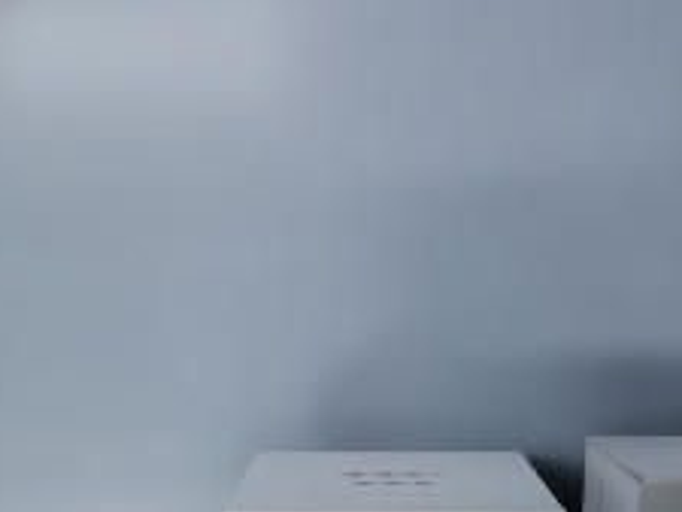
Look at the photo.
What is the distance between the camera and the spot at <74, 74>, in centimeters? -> About 13.6 cm from the camera.
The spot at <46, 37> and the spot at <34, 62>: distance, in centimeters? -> About 0.5 cm.
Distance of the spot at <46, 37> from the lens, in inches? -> Looks like 5.4 in.
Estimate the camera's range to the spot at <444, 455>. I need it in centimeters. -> About 11.3 cm from the camera.
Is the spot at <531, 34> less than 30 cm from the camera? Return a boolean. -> true
